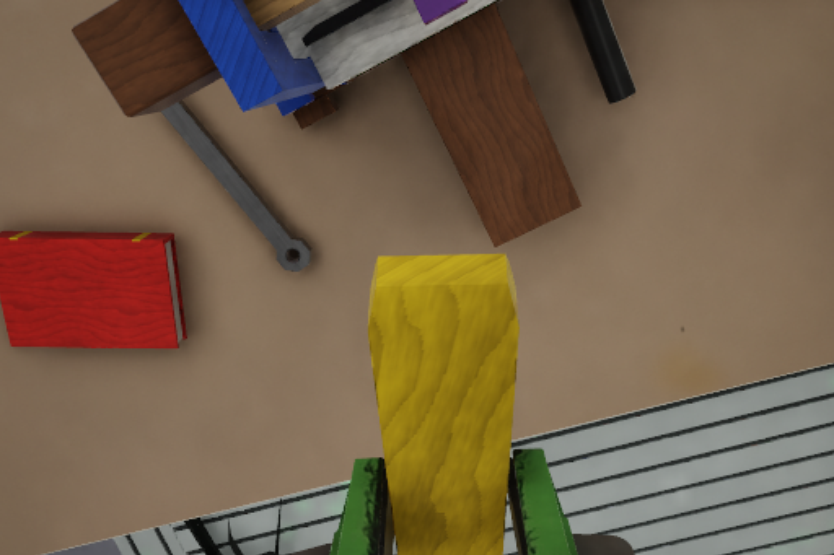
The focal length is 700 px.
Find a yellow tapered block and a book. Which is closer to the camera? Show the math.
Yellow tapered block: pixel (461, 485), depth ≈ 14.0 cm
Book: pixel (139, 298), depth ≈ 42.8 cm
Depths: 14.0 < 42.8
Closer to the camera: yellow tapered block
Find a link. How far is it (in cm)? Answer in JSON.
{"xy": [282, 236], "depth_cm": 42.5}
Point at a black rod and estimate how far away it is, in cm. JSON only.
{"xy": [619, 78], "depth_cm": 36.6}
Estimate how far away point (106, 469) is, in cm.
49.2
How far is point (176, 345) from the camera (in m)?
0.44
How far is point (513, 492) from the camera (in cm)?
14.0
